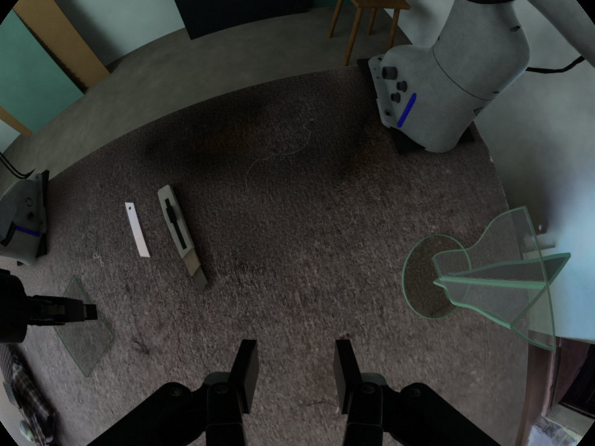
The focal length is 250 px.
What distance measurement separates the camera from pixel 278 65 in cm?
129.6

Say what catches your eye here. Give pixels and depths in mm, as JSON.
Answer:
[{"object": "clear green glass structure", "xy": [488, 286], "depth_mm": 201}, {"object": "white strip", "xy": [140, 244], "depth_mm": 337}, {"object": "utility knife", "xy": [170, 200], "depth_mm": 338}]

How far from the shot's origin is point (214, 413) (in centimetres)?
6.5

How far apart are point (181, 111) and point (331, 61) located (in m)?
1.302

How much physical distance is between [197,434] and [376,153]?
1.261 feet

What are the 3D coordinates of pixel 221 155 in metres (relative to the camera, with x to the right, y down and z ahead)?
(-0.118, -0.105, 0.359)

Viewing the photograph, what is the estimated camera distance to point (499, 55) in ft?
0.480

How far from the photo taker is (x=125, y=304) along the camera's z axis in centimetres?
32.5

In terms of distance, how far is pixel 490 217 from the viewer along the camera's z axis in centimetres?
34.0

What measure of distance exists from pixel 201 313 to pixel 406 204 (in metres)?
0.343

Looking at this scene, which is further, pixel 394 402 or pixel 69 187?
pixel 69 187

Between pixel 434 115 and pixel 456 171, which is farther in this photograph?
pixel 456 171

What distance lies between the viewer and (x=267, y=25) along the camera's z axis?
53.77 inches

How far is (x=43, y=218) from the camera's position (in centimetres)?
33.5

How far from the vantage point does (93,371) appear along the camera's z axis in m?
0.301

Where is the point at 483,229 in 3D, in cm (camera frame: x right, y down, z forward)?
(31.7, 1.0, 33.7)

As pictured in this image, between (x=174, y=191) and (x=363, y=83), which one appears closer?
(x=174, y=191)

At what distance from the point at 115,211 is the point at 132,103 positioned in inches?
58.17
